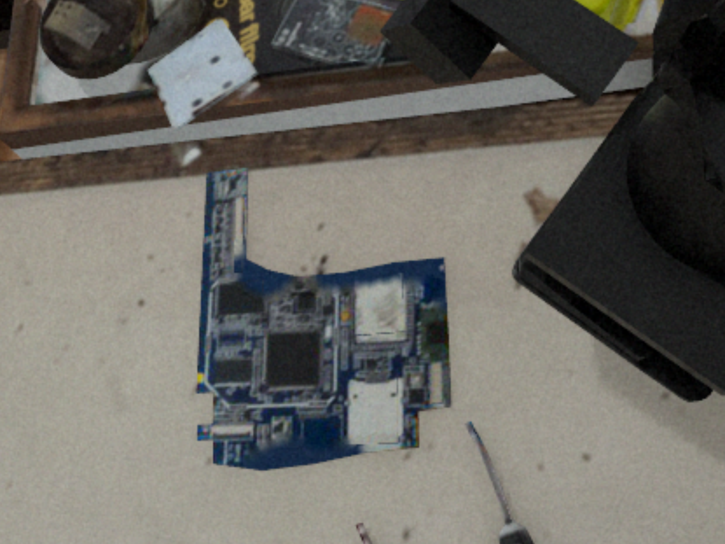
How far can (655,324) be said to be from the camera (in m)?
0.32

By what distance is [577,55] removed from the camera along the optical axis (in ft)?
1.04

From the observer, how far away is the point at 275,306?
0.46 m

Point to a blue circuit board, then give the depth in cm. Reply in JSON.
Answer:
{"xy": [379, 327], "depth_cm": 44.5}

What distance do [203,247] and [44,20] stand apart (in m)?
0.13

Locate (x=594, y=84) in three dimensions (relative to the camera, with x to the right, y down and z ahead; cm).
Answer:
(6.2, -5.0, 31.7)

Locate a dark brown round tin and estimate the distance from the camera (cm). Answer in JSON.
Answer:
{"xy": [74, 30], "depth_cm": 50.1}

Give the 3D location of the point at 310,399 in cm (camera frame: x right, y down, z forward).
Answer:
(-2.0, 4.9, 44.3)

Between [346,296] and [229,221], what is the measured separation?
0.206ft

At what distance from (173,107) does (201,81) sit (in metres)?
0.02

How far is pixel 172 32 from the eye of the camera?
1.683 feet

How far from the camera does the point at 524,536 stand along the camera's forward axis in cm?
39.9

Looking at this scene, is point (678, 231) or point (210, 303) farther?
point (210, 303)

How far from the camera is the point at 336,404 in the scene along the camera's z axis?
439 millimetres

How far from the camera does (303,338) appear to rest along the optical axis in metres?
0.45

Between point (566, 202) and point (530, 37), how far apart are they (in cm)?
4.6

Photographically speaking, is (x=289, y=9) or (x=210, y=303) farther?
(x=289, y=9)

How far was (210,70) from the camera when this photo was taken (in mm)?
498

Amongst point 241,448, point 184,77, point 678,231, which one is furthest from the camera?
point 184,77
